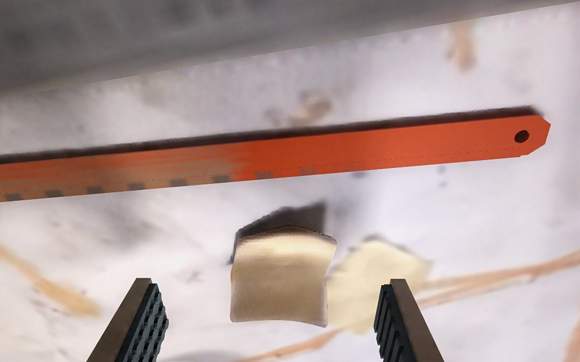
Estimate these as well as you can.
(1) Exercise: find the lateral displacement from the fingertips to the orange hacksaw blade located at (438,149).
Solution: 4.8 cm to the right.
(2) In the wrist view, how should the gripper be shifted to sit in line with pixel (99,164)?
Solution: About 5.0 cm to the left and 3.9 cm up.
(3) From fingertips to pixel (165,150), what's the distance?
Solution: The gap is 5.4 cm.
(4) Give the distance from the end effector fingertips to pixel (302,267).
Solution: 1.5 cm from the fingertips.
(5) How far into the scene is the orange hacksaw blade, counting from the camera?
Solution: Close to 9.9 cm.
